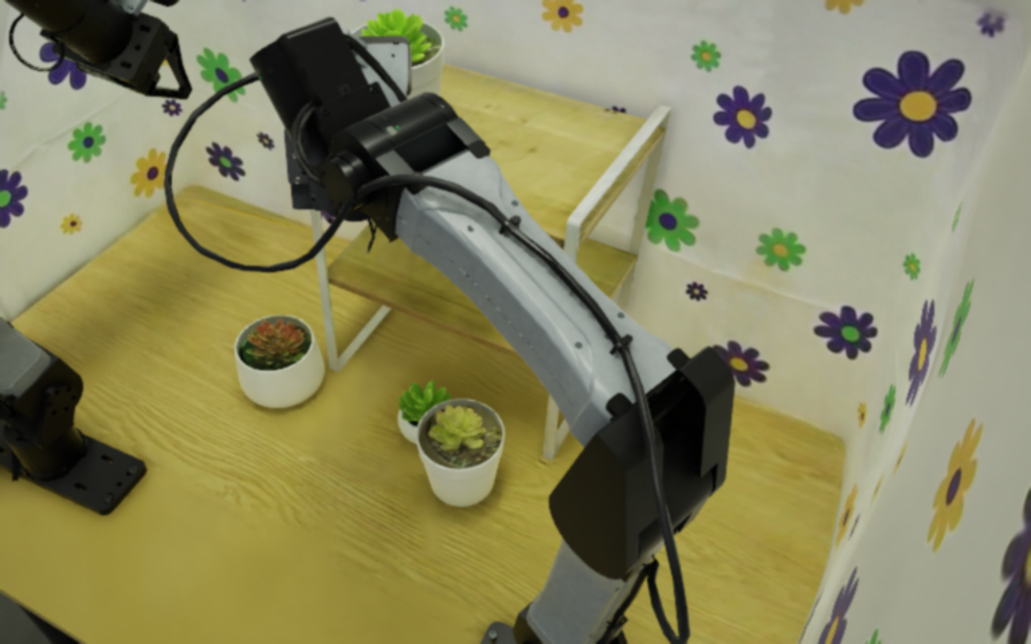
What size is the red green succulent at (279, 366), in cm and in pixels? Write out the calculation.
Real span ≈ 11.2 cm
Endpoints: (267, 316), (290, 406)
Span in pixels = sqrt((290 - 267)^2 + (406 - 316)^2) = 93 px
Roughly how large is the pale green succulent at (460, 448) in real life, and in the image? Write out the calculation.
Real span ≈ 11.6 cm
Endpoints: (460, 398), (460, 506)
Span in pixels = 506 - 398 = 108 px
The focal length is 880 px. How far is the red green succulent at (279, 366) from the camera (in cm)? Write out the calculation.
Depth = focal length * real span / span in pixels = 880 * 11.2 / 93 = 106.0 cm
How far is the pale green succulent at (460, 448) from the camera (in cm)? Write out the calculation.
Depth = focal length * real span / span in pixels = 880 * 11.6 / 108 = 94.5 cm
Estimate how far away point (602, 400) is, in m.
0.46
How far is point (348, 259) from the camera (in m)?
0.99
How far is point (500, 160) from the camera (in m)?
0.84
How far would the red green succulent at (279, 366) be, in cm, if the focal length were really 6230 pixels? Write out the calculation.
Depth = focal length * real span / span in pixels = 6230 * 11.2 / 93 = 750.3 cm
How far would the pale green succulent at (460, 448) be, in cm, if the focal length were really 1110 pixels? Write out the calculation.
Depth = focal length * real span / span in pixels = 1110 * 11.6 / 108 = 119.2 cm
